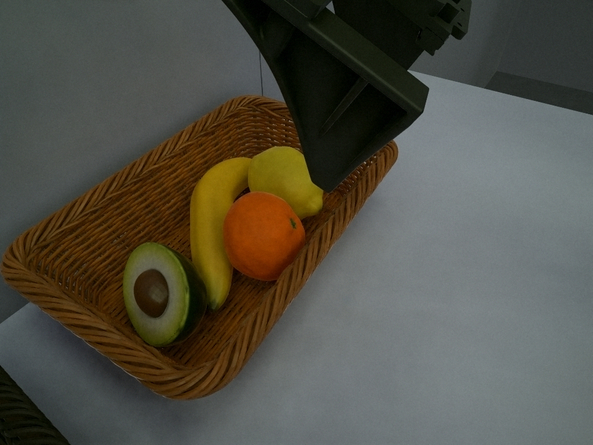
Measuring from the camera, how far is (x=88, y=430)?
26.0 centimetres

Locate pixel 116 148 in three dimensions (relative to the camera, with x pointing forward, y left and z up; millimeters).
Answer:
(352, 159, 65)

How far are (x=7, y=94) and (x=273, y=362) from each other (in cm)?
25.8

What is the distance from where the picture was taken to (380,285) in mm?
342

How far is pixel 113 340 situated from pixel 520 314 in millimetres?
301

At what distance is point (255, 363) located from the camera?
0.292m

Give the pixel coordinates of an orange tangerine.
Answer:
(263, 239)

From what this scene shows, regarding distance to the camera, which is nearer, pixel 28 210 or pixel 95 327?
pixel 95 327

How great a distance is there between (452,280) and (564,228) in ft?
0.470

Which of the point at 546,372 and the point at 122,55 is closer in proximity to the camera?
the point at 546,372

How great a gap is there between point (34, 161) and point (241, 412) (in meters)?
0.236

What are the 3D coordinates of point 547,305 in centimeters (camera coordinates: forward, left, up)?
(32.8, -20.7, -6.9)

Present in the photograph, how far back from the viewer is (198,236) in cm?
32.7

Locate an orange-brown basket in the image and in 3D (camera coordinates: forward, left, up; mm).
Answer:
[246, 331], at (228, 28, -63)

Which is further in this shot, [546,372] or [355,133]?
[546,372]

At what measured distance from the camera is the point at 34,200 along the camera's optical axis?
0.307m

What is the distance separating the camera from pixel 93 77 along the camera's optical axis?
1.014ft

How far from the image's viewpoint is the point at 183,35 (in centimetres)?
36.5

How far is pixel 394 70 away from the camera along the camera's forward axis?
151 mm
